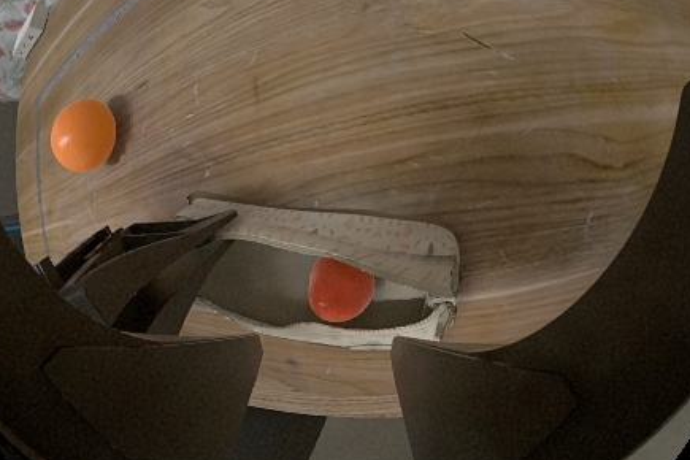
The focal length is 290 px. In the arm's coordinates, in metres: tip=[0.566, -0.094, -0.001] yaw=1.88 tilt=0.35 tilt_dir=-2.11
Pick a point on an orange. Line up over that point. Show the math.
Orange: pixel (92, 127)
Where the gripper would land: (348, 303)
Offset right in the picture ≈ -0.239 m
Offset up in the picture ≈ 0.118 m
Picture right, in the arm's axes = (cos(yaw), sin(yaw)) = (cos(1.88), sin(1.88)) = (-0.304, 0.953)
Picture up, in the arm's axes = (-sin(yaw), cos(yaw)) = (-0.953, -0.304)
Move = offset right × picture right + offset up × picture up = -0.239 × (-0.304, 0.953) + 0.118 × (-0.953, -0.304) = (-0.040, -0.264) m
New position = tip + move = (0.566, -0.094) + (-0.040, -0.264) = (0.526, -0.358) m
Length of the move = √((-0.040)² + (-0.264)²) = 0.267 m
Lined up already (within 0.02 m)? 0.267 ≥ 0.02, so no
